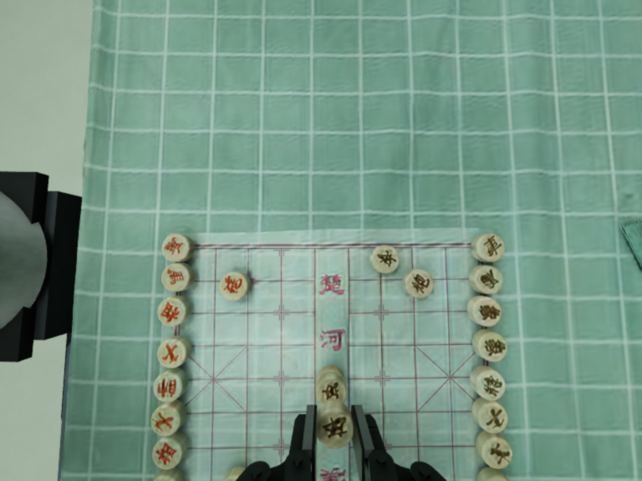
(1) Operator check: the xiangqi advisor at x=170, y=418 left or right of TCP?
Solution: left
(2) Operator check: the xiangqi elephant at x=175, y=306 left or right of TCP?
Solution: left
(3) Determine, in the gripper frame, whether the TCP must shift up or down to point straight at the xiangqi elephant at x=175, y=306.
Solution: up
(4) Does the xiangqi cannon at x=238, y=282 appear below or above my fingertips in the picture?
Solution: above
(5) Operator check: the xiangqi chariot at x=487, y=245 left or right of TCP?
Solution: right
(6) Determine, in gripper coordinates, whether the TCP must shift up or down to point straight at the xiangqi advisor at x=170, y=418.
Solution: down
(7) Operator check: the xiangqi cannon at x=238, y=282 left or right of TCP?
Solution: left
